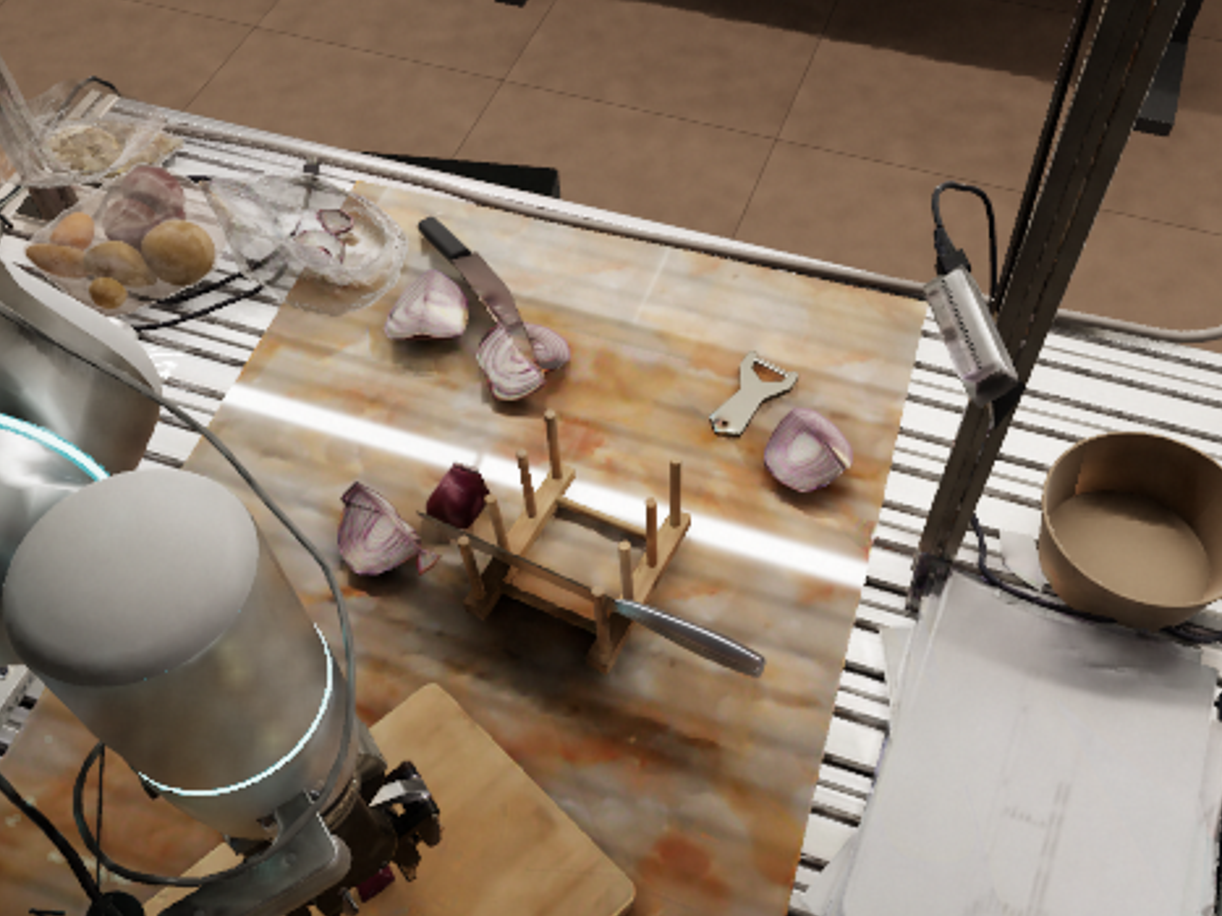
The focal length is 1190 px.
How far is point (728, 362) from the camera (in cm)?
111.7
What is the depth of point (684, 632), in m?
0.853
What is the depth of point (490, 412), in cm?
109.0
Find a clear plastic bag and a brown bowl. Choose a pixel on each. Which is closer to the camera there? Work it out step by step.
Clear plastic bag: pixel (273, 252), depth ≈ 112.3 cm
Brown bowl: pixel (1152, 548), depth ≈ 99.3 cm
Comparison: 99.3 < 112.3
Answer: brown bowl
